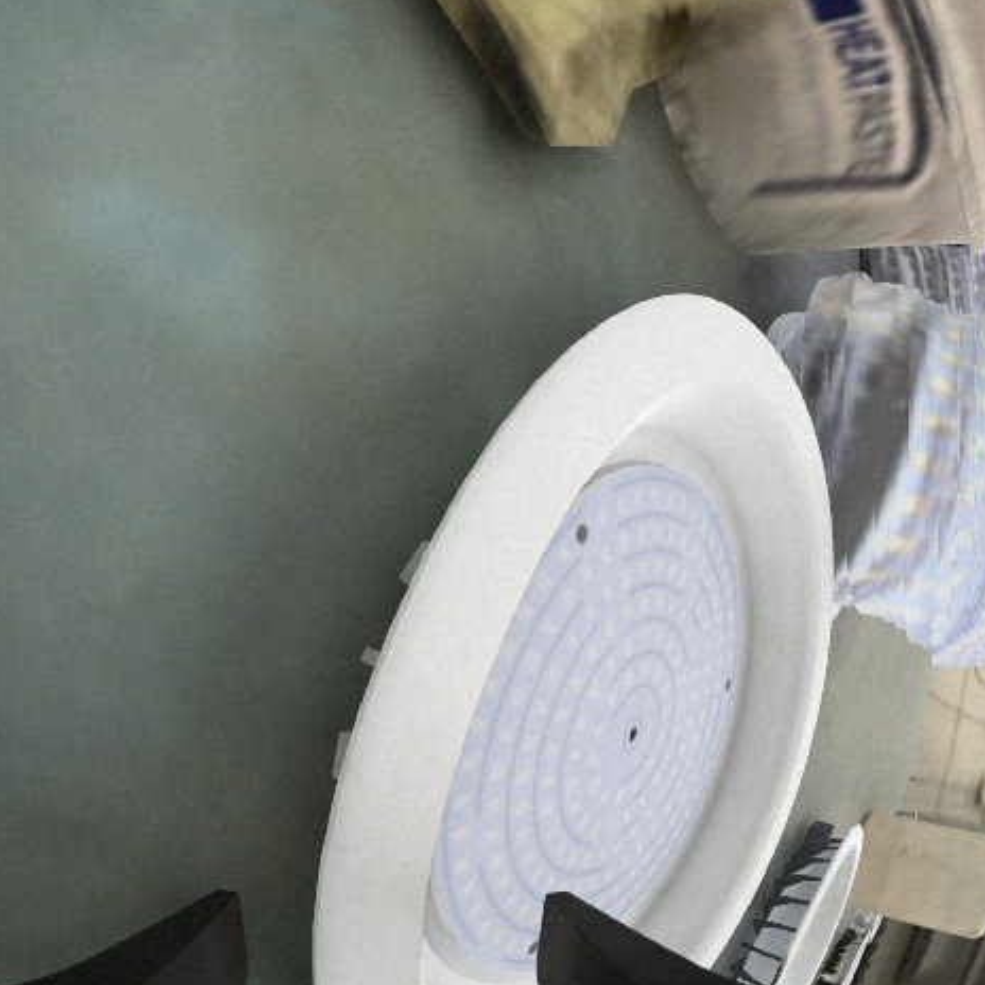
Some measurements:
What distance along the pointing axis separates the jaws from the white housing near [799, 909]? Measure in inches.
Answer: 6.1 inches
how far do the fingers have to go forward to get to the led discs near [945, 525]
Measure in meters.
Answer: 0.056 meters
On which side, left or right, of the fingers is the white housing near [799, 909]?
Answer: right
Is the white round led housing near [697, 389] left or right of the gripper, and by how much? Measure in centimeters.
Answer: 4.9 centimeters to the right
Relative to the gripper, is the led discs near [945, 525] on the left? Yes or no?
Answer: no
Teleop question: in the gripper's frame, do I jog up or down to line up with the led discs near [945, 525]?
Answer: up
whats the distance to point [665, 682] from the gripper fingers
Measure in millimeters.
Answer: 86 millimeters
